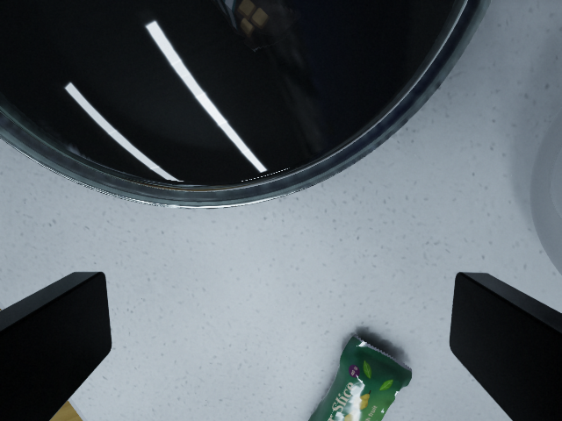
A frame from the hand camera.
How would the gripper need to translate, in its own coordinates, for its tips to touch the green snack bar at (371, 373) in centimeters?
6.6 centimeters to the right, 11.6 centimeters down and 11.2 centimeters forward from the fingertips.
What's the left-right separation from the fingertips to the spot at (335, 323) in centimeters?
Best guess: 4.3 centimeters to the right.
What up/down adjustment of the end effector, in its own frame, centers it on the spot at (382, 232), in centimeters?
The gripper's vertical error to the spot at (382, 232), expressed in its own frame, is 1.6 centimeters down.
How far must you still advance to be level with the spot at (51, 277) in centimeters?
13.2 centimeters from the fingertips.
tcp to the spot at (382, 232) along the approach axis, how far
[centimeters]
About 13.0 centimeters along the axis.
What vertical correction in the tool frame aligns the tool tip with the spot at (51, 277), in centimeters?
The up/down move of the end effector in its own frame that lines it up with the spot at (51, 277) is 5.1 centimeters down.
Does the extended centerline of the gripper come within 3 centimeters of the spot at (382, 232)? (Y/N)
N.
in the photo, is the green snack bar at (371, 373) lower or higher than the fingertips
In the photo, the green snack bar at (371, 373) appears lower than the fingertips.
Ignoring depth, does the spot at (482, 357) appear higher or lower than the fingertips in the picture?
In the picture, the spot at (482, 357) appears lower than the fingertips.
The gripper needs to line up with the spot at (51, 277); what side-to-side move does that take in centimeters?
17.3 centimeters to the left or so.
